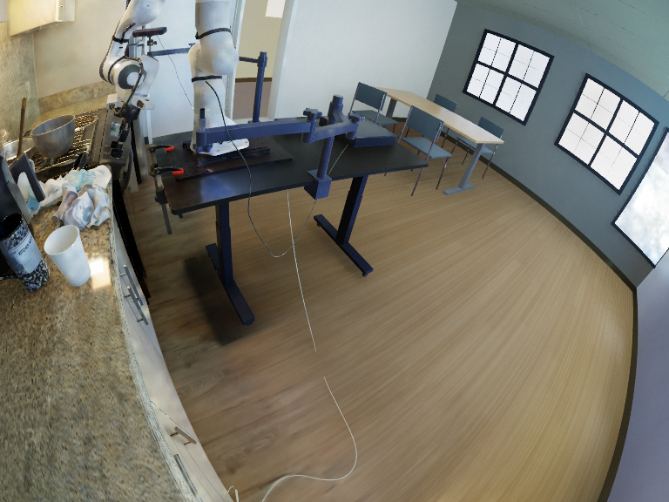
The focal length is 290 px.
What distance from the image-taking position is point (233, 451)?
3.180 ft

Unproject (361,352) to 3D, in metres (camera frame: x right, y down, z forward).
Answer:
(0.144, 0.532, 1.466)

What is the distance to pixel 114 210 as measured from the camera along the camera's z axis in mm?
917

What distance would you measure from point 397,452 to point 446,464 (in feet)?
0.88

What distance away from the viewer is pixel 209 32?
25.13 inches

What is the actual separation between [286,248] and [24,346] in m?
1.63

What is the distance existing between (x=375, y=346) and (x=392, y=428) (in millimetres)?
460

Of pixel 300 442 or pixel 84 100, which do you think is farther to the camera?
pixel 84 100

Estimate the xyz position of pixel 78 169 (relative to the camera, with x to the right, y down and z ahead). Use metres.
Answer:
(-0.847, -0.270, 0.679)

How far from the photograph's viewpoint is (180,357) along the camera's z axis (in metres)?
1.21

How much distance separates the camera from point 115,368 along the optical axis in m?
0.37

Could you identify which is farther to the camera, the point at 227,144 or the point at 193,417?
the point at 193,417

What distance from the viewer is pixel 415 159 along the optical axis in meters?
1.39

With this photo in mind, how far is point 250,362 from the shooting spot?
1.29 metres

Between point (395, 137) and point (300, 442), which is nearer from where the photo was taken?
point (300, 442)

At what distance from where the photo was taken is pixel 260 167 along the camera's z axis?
3.304 feet

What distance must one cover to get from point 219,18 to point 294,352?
1425 millimetres
